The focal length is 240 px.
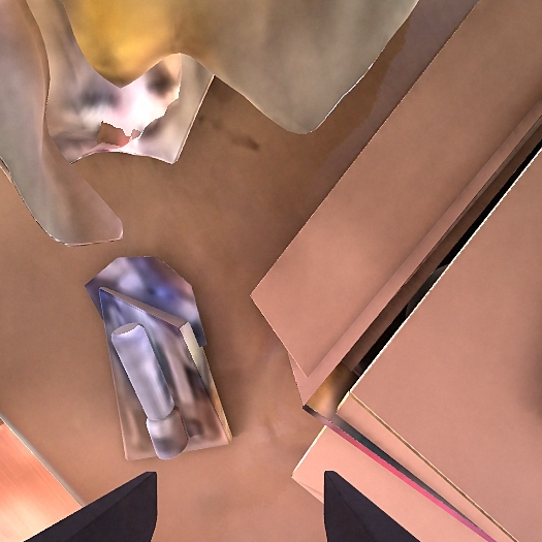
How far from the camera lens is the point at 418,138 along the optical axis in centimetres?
16.3

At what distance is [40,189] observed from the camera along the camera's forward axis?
0.082 m

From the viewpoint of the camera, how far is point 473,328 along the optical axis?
131mm

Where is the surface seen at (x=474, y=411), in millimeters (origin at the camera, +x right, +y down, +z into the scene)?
(111, 78, 131)

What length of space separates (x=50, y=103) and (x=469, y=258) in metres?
0.298

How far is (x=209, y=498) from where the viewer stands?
0.216 meters

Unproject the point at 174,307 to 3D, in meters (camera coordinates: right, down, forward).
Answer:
(-0.078, 0.030, 0.193)

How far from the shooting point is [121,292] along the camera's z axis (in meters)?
0.190

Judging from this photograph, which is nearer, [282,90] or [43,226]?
[43,226]

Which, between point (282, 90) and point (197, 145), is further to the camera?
point (197, 145)

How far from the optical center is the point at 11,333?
0.681 feet

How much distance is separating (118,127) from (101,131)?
13 millimetres

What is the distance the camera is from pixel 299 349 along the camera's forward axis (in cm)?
15.4

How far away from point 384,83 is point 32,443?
0.448 metres

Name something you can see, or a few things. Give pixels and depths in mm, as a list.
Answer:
- small plastic packet (156, 419): 180 mm

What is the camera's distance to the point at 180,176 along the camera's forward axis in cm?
21.2

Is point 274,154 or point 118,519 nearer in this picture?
point 118,519

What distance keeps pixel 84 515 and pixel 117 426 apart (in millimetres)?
230
